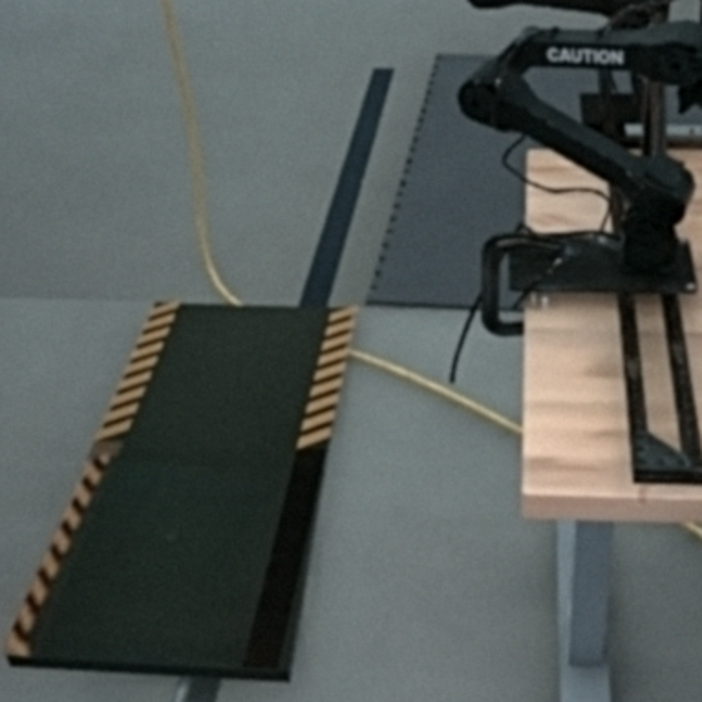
**Compute the norm of the vector from the spot at <631, 686> to the spot at <510, 474>. Give it in cm. Digits only.**
54

**how far away is the spot at <631, 686> from the camera in this shot
Give it in cm. Digits only.**
195

**What depth would a depth sensor at the camera report for the spot at <412, 200>? Give it in cm. Digits only.**
322

